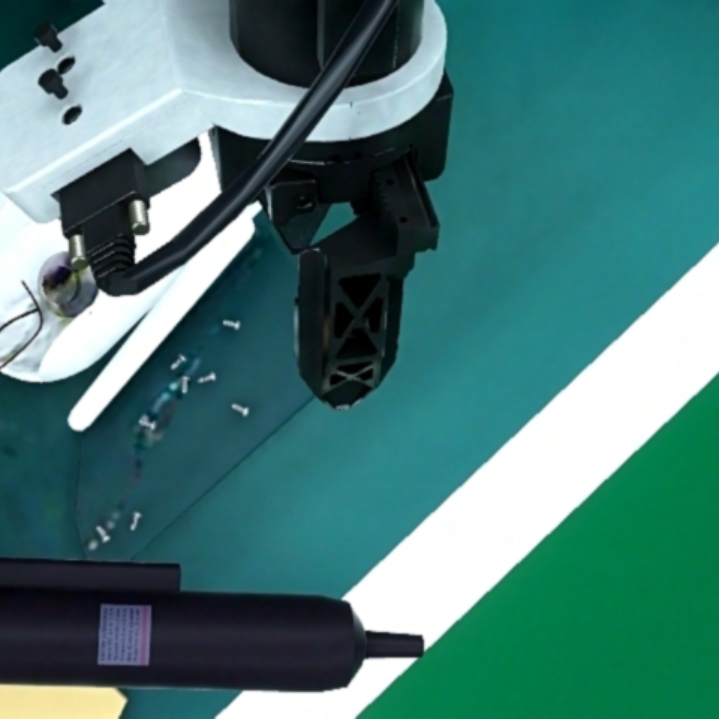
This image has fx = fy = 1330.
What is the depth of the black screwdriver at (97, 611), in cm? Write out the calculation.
Actual span ≈ 4.3 cm
Endpoints: (95, 687), (99, 560)
Span in the image = sqrt((99 - 95)^2 + (687 - 560)^2) = 127 px
Depth = focal length * actual span / span in the image = 1330 * 4.3 / 127 = 45.0 cm
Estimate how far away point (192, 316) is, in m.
0.573
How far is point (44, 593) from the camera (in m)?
0.454
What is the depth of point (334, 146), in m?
0.333
